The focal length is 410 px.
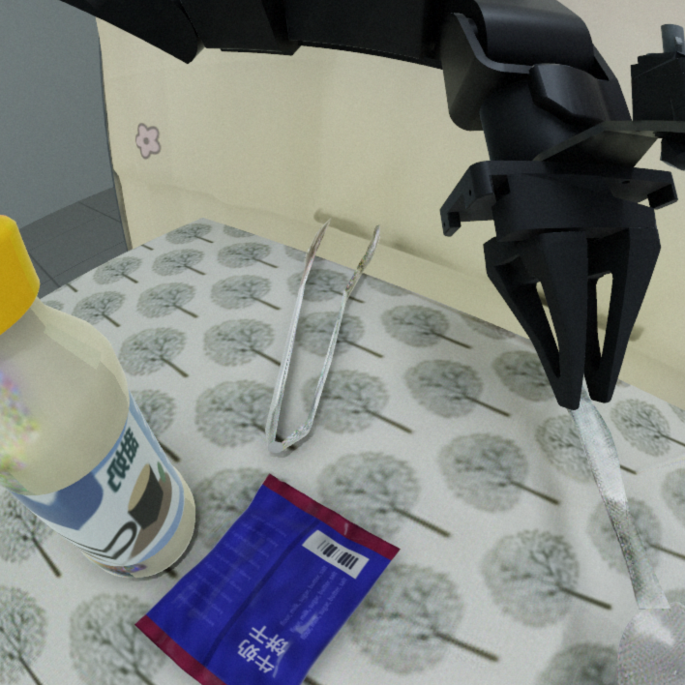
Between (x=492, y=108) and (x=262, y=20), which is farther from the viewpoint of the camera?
(x=262, y=20)

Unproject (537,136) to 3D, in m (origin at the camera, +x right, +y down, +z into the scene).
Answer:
(0.077, -0.086, 0.141)

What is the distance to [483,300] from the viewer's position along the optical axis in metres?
0.38

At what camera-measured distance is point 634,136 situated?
10.4cm

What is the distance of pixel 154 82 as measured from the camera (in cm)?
47.4

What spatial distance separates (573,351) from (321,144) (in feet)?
1.09

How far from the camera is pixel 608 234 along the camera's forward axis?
143 mm

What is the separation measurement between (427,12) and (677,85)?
0.18 metres

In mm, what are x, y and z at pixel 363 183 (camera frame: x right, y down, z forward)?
(18, -154, 380)

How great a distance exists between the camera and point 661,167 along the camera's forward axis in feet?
0.70

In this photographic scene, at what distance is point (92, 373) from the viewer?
10.1cm

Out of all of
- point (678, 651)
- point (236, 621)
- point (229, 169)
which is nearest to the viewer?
point (678, 651)

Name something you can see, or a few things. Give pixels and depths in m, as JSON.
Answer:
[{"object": "metal spoon", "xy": [656, 657], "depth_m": 0.076}, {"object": "white glue bottle", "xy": [36, 413], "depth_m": 0.085}]

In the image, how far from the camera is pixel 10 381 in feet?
0.27

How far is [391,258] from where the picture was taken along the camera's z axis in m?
0.42

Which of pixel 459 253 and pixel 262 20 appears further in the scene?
pixel 459 253

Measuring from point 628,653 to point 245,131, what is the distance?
529mm

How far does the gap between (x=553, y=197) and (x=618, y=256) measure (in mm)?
40
